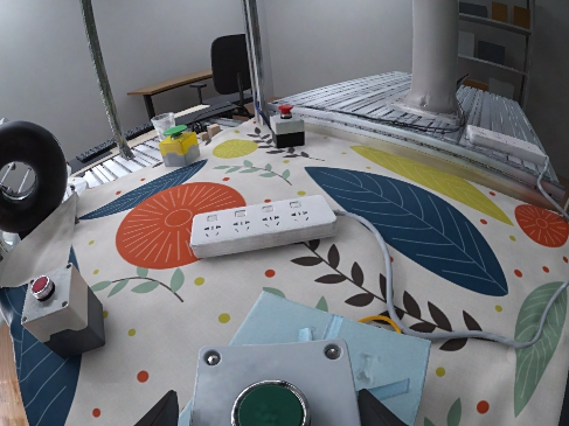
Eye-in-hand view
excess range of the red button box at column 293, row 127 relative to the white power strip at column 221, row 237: 0.275 m.
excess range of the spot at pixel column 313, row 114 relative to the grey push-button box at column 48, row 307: 0.506 m.
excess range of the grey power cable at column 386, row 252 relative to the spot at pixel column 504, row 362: 0.132 m.
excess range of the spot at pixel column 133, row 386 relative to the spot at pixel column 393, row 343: 0.031 m.
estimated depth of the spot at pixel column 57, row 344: 0.204 m.
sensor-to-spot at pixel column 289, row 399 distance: 0.081 m.
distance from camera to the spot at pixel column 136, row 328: 0.267 m.
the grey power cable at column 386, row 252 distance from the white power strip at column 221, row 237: 0.215 m.
